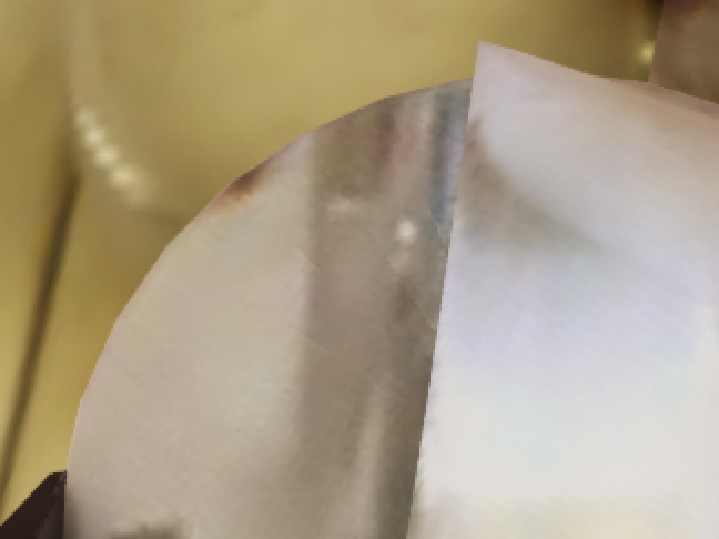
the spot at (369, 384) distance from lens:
17 centimeters.
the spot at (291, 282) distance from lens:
17 centimeters.
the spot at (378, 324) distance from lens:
17 centimeters.
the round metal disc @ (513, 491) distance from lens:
15 centimeters.
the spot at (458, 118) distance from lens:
18 centimeters.
